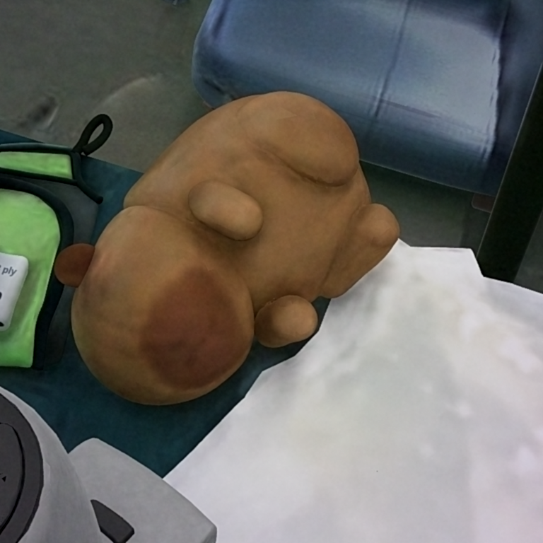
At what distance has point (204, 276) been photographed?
24.26 inches

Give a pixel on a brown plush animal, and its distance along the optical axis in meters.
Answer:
[305, 235], 0.652 meters

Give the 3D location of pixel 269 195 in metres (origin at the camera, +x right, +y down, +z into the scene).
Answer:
(-0.001, -0.044, 0.641)

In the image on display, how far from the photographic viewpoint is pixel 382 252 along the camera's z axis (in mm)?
689

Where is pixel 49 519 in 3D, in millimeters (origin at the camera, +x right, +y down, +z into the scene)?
(-52, 58, 260)

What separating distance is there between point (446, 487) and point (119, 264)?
0.231 meters

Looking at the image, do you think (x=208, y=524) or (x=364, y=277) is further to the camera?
(x=364, y=277)

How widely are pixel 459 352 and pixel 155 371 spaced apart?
8.00 inches

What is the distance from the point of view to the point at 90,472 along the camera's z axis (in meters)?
0.419

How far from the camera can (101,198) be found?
0.756 m

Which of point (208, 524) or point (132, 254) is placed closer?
point (208, 524)

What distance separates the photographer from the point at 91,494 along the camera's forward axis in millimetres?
412

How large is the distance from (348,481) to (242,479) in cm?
6.2

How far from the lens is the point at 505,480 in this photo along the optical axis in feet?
2.163

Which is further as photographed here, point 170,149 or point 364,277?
point 364,277

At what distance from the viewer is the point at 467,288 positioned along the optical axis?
73.2 cm

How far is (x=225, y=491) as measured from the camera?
64.5 centimetres
